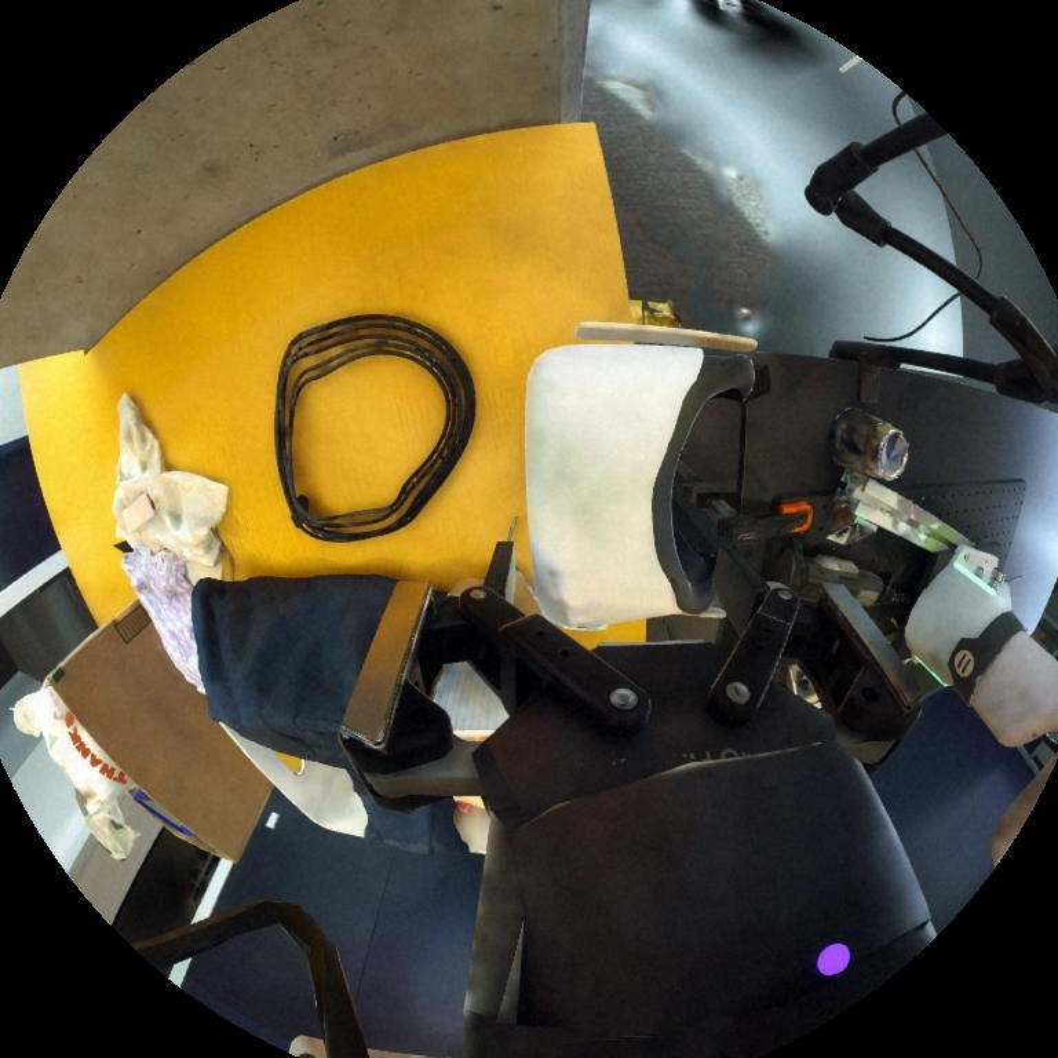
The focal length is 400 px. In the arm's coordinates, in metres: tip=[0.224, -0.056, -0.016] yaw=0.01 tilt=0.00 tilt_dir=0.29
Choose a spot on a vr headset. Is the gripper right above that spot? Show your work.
Vr headset: at (602, 470)
Going straight down, the gripper lands at: (607, 521)
Offset right in the image ≈ -0.005 m
Offset up in the image ≈ 0.027 m
Image right, in the arm's axes = (cos(yaw), sin(yaw)) = (cos(0.01), sin(0.01)) = (1.000, 0.010)
Image up, in the arm's axes = (-sin(yaw), cos(yaw)) = (-0.010, 1.000)
Move = offset right × image right + offset up × image up = -0.005 × (1.000, 0.010) + 0.027 × (-0.010, 1.000) = (-0.005, 0.027) m
Goal = tip + move = (0.224, -0.056) + (-0.005, 0.027) = (0.219, -0.029) m
Length of the move = √((-0.005)² + 0.027²) = 0.027 m
Lined up (within 0.02 m)? 0.027 ≥ 0.02, so no
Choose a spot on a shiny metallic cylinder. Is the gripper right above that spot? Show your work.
Shiny metallic cylinder: at (846, 442)
Going straight down, the gripper lands at: (607, 521)
Offset right in the image ≈ 0.258 m
Offset up in the image ≈ 0.035 m
Image right, in the arm's axes = (cos(yaw), sin(yaw)) = (cos(0.01), sin(0.01)) = (1.000, 0.010)
Image up, in the arm's axes = (-sin(yaw), cos(yaw)) = (-0.010, 1.000)
Move = offset right × image right + offset up × image up = 0.258 × (1.000, 0.010) + 0.035 × (-0.010, 1.000) = (0.258, 0.038) m
Goal = tip + move = (0.224, -0.056) + (0.258, 0.038) = (0.482, -0.018) m
Length of the move = √(0.258² + 0.038²) = 0.261 m
Lined up (within 0.02 m)? 0.261 ≥ 0.02, so no
